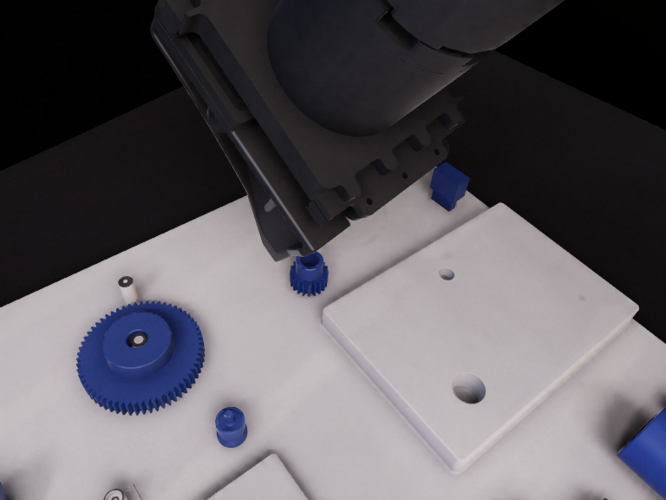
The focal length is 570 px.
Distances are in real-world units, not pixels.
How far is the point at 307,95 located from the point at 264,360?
16.7 centimetres

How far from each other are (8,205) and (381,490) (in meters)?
0.30

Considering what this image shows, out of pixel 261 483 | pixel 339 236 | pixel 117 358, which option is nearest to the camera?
pixel 261 483

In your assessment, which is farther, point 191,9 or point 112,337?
point 112,337

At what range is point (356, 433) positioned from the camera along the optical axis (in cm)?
28.0

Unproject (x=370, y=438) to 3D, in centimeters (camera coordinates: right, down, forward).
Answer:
(1.8, 9.2, 27.9)

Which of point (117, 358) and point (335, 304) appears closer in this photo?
point (117, 358)

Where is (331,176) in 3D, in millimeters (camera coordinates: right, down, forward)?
(0, -24, 188)

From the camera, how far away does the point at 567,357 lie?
300mm

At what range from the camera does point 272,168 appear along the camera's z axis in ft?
0.67

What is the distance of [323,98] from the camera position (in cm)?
17.7

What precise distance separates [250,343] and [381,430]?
8.4cm

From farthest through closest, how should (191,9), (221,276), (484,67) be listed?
(484,67), (221,276), (191,9)

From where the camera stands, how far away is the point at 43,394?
28.4 centimetres

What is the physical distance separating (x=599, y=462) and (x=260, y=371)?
6.84 inches

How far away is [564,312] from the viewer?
0.32 m

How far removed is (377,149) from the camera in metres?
0.20

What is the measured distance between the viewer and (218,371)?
298 mm

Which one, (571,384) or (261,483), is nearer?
(261,483)

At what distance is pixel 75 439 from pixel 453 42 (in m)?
0.24

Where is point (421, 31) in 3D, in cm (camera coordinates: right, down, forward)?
(2.2, -5.4, 14.2)

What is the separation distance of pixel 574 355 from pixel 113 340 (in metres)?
0.24

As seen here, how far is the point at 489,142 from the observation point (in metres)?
0.45
